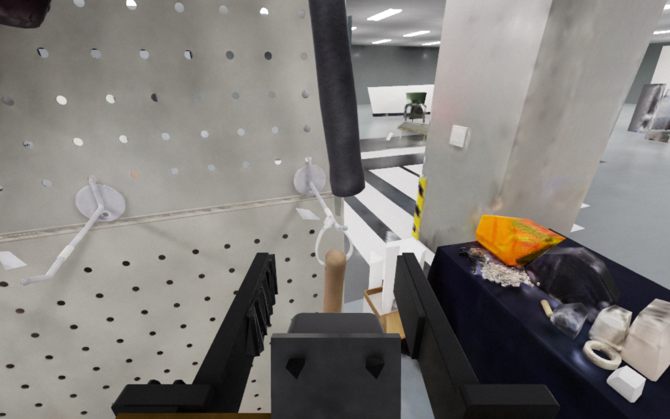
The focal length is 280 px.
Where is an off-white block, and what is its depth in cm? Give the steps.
Location: (605, 326)
Endpoints: (604, 343), (622, 308)
Span in pixels = √((622 - 604)² + (343 - 308)²) = 39 px
Physical span ≈ 12.3 cm
Distance from the camera = focal length · physical span / span in pixels = 280 · 12.3 / 39 = 88.3 cm
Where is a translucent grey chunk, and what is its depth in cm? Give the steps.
Location: (565, 317)
Endpoints: (559, 329), (581, 302)
Span in pixels = √((581 - 559)² + (329 - 302)²) = 35 px
Physical span ≈ 11.3 cm
Distance from the camera = focal length · physical span / span in pixels = 280 · 11.3 / 35 = 90.4 cm
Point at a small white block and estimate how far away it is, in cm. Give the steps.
Location: (621, 382)
Endpoints: (618, 393), (635, 371)
Span in pixels = √((635 - 618)² + (393 - 371)²) = 28 px
Physical span ≈ 7.2 cm
Distance from the camera = focal length · physical span / span in pixels = 280 · 7.2 / 28 = 72.0 cm
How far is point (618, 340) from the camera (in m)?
0.83
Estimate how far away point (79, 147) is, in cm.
21.1
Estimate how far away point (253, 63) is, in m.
0.23
